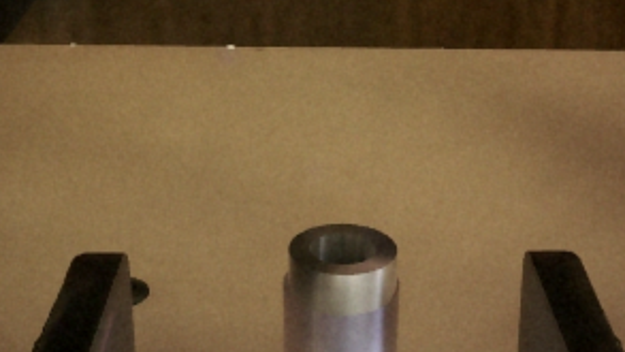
How far back from the lens is the foosball stick seen at (x=329, y=344)?

Roughly 15.3 cm.

How far back from the lens is point (x=165, y=18)?

Roughly 99.7 cm.

How far back from the lens is point (x=282, y=261)?

Roughly 27.1 cm.

How far back from the lens is point (x=201, y=35)?

Roughly 100.3 cm.

